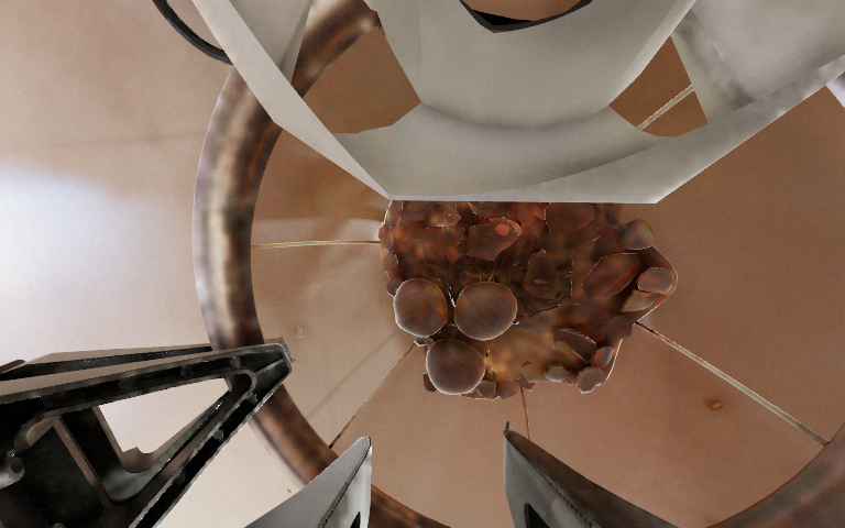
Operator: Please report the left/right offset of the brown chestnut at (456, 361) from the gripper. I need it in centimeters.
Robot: 1.1 centimeters to the right
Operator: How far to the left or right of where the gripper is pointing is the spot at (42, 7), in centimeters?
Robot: 28.2 centimeters to the left
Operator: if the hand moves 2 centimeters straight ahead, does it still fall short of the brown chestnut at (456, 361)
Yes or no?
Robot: yes
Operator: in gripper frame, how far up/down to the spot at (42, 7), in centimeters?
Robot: 23.1 centimeters up
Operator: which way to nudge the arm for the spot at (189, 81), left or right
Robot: left
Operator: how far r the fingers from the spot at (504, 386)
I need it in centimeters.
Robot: approx. 6.6 centimeters
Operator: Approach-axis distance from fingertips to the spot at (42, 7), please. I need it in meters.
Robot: approx. 0.150 meters
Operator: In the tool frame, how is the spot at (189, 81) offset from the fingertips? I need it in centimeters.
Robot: 15.9 centimeters to the left, 16.6 centimeters up, 12.2 centimeters forward
